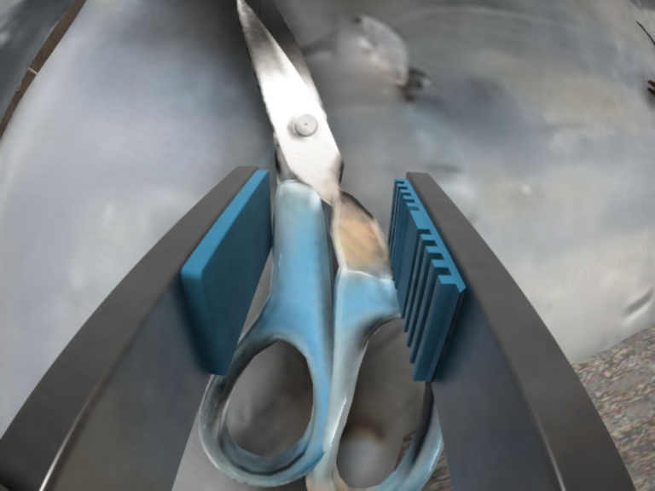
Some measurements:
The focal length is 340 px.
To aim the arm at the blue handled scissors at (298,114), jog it 10 millimeters left and 23 millimeters up.
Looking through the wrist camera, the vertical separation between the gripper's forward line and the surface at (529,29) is 65 millimeters up.
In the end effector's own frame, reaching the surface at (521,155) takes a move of 72 millimeters right, 11 millimeters up and 36 millimeters forward.
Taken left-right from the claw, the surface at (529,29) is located 85 millimeters right.
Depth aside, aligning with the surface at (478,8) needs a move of 60 millimeters right and 69 millimeters up.
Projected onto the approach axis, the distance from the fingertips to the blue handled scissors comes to 16 millimeters.
